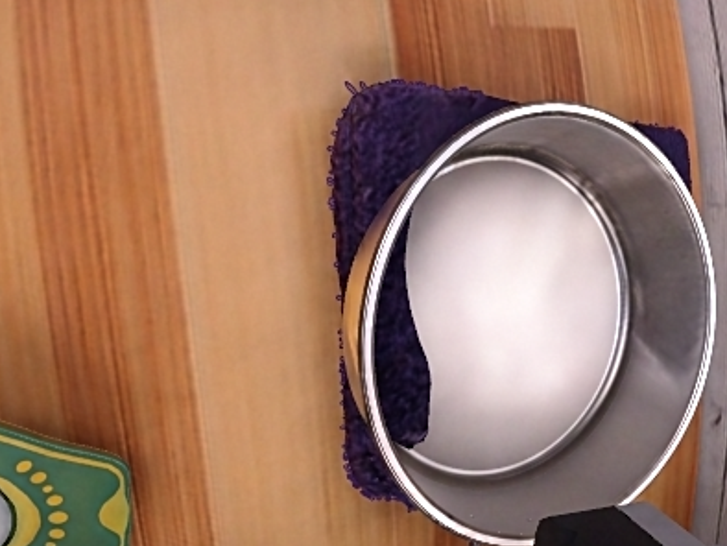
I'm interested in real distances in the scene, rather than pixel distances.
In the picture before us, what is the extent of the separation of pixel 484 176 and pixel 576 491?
0.081 metres

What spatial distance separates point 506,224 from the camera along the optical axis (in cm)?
17.6

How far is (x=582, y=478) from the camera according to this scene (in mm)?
173

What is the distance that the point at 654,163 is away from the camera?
160mm

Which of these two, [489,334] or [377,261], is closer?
[377,261]

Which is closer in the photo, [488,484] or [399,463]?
[399,463]

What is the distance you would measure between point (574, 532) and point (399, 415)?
0.089 meters

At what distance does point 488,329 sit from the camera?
17.5 centimetres

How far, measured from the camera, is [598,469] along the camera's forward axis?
173mm

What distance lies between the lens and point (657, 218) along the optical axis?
173 mm

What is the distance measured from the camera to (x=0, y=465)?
12.5 cm

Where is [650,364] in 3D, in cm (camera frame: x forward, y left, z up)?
(18.2, -7.7, -2.5)

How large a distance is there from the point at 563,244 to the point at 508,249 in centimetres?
1.8

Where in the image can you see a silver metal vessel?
[572, 308]

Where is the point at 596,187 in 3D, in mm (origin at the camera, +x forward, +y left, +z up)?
(181, -62, 22)

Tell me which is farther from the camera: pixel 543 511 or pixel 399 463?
pixel 543 511

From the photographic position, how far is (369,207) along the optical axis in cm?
15.9

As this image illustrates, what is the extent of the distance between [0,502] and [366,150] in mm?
108
